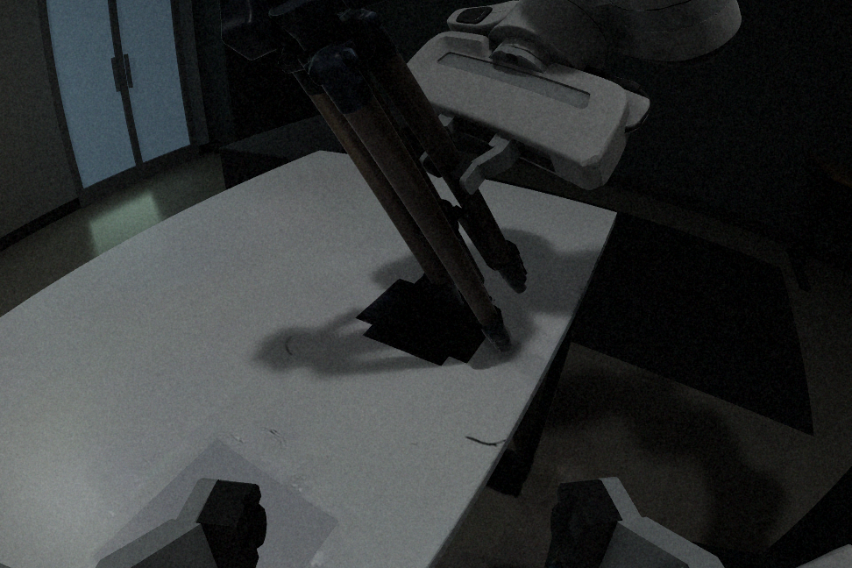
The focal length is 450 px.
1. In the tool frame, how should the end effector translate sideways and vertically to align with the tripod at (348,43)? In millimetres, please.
27 to the left, 136 up
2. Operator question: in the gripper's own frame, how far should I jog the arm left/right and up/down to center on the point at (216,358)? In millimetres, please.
218 to the left, 137 down
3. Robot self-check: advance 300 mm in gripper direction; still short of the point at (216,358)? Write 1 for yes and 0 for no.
1
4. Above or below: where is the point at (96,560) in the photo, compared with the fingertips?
below
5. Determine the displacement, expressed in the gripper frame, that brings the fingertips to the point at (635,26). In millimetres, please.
166 to the right, 189 up, 224 forward
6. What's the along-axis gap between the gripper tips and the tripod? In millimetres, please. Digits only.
138
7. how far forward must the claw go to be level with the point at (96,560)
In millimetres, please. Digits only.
116
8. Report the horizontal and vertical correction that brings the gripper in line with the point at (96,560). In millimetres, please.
263 to the left, 214 down
